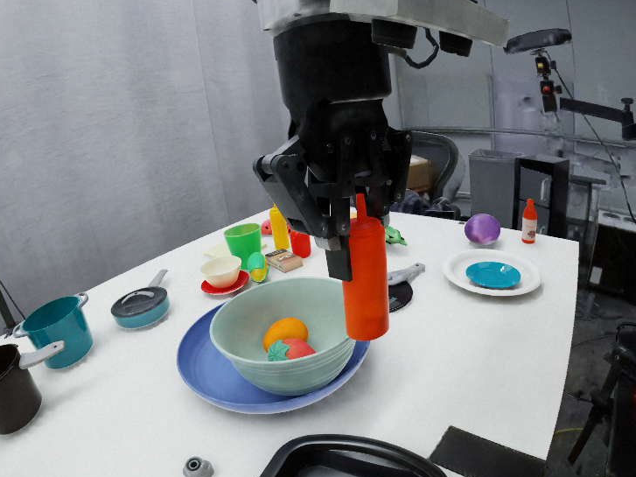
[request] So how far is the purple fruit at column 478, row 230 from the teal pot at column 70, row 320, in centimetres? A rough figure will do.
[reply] 76
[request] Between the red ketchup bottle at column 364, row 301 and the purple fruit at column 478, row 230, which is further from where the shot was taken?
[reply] purple fruit
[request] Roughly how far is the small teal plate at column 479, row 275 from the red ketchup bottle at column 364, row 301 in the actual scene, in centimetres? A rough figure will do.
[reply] 40
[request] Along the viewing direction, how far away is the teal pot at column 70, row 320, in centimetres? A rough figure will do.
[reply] 45
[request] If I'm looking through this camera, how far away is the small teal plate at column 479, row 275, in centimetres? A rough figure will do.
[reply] 57
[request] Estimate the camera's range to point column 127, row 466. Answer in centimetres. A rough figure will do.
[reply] 28
